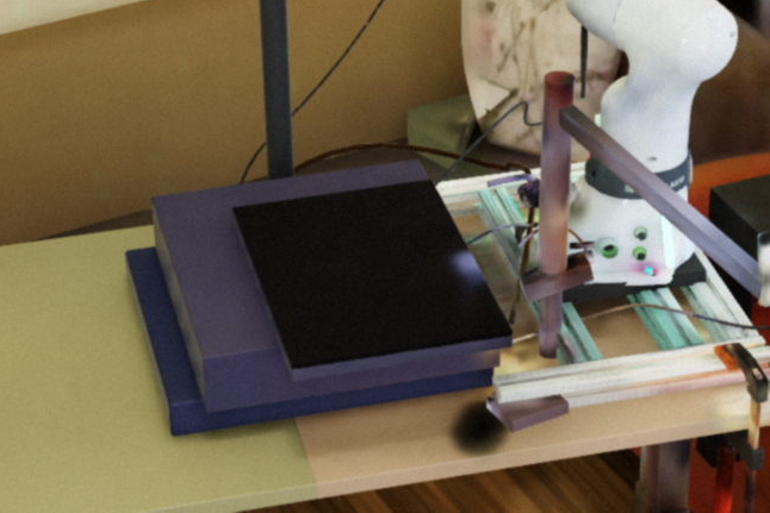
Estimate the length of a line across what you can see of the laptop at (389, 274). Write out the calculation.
True size ≈ 26.4 cm
Endpoints: (260, 294), (475, 261)
Size in the image = √((475 - 260)² + (294 - 261)²) = 218 px
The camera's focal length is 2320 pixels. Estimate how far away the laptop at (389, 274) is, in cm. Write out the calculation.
Distance = focal length × true size / size in the image = 2320 × 26.4 / 218 = 281.0 cm
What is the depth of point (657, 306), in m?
2.893
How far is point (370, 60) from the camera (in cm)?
428.4
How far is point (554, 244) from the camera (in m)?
2.789
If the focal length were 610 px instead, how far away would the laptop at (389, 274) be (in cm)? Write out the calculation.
Distance = focal length × true size / size in the image = 610 × 26.4 / 218 = 73.9 cm
